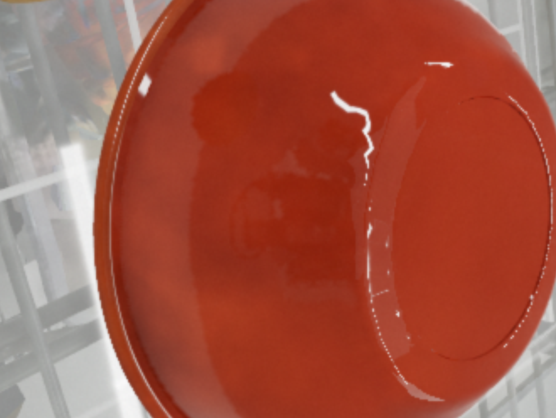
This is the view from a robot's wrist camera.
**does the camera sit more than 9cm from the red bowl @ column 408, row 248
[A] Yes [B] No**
A

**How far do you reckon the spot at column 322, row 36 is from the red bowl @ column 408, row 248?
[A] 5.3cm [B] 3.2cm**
A

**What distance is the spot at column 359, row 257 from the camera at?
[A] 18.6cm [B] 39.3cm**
A

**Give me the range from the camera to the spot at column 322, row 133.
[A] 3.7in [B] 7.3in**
B

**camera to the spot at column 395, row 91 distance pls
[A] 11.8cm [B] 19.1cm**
B

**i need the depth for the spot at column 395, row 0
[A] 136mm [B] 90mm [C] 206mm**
C

